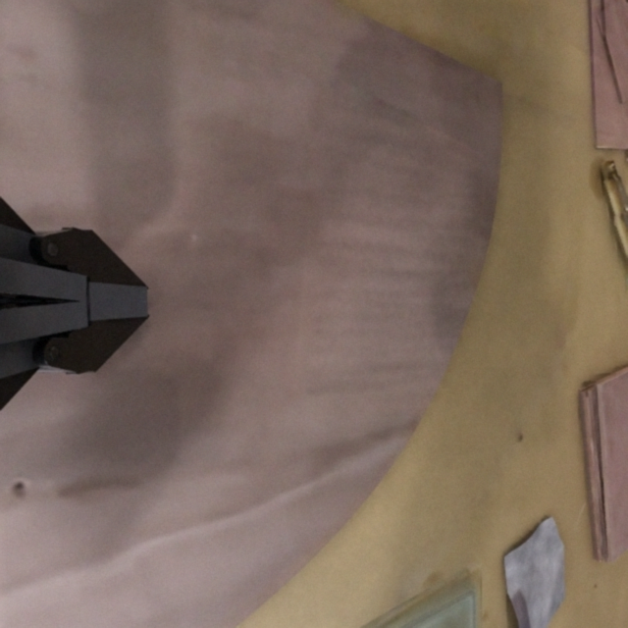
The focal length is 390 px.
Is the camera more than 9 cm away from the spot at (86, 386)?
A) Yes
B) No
A) Yes
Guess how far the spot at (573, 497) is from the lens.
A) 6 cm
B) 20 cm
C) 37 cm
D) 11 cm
C) 37 cm
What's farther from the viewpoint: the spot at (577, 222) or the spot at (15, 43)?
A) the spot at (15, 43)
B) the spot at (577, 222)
B) the spot at (577, 222)
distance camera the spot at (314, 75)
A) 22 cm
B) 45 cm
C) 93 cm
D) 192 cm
A) 22 cm
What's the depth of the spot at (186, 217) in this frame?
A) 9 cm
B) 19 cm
B) 19 cm
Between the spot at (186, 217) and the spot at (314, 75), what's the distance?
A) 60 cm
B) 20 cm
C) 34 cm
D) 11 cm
D) 11 cm
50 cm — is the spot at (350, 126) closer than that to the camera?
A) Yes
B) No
A) Yes
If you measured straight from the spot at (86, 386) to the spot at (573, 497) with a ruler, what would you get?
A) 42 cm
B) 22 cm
A) 42 cm
